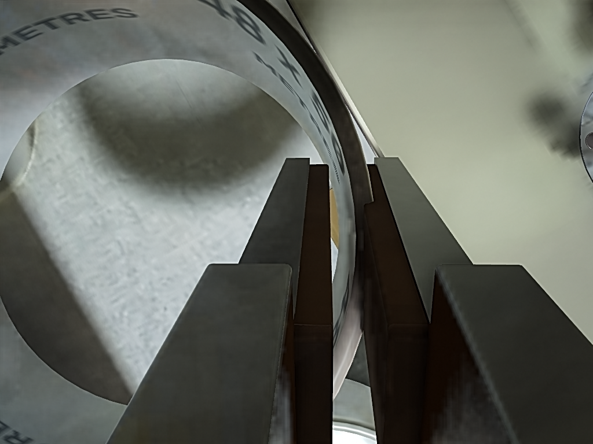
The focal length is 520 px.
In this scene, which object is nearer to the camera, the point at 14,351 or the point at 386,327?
the point at 386,327

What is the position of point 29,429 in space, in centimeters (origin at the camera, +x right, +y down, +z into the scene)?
(-4.7, 3.7, 9.3)

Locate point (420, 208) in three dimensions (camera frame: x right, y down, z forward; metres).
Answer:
(0.014, -0.002, 0.061)

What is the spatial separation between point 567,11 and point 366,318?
0.19 meters

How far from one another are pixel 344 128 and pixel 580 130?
16.7 cm

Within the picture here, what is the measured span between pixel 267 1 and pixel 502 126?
0.15 metres

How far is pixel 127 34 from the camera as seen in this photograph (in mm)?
101

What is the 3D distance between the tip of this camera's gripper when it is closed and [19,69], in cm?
6.8

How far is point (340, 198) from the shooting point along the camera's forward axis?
94mm

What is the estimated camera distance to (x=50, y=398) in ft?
0.35

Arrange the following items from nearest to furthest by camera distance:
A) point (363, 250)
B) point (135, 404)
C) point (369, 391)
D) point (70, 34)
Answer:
point (135, 404) → point (363, 250) → point (70, 34) → point (369, 391)

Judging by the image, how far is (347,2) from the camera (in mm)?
200

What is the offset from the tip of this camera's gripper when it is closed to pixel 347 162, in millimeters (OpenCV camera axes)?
(-1, -5, -20)

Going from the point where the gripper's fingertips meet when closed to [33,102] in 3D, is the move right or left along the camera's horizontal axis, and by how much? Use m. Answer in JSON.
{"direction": "left", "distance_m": 0.064}

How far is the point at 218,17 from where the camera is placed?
0.08 meters

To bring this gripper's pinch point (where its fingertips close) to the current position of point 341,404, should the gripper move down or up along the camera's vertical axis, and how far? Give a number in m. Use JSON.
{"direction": "down", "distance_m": 0.059}

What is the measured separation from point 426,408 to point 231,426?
2.2 cm

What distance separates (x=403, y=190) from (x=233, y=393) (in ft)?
0.15

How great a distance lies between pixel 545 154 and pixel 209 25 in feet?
0.51

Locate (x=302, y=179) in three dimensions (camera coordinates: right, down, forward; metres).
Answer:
(0.001, -0.006, 0.072)

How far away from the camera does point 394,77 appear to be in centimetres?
19.9

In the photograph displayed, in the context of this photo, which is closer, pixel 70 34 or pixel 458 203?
pixel 70 34

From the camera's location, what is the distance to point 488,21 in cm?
19.9

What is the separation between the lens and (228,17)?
0.250 ft

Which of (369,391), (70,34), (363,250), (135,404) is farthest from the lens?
(369,391)

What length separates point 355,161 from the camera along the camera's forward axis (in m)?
0.07

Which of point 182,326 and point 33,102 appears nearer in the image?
point 182,326
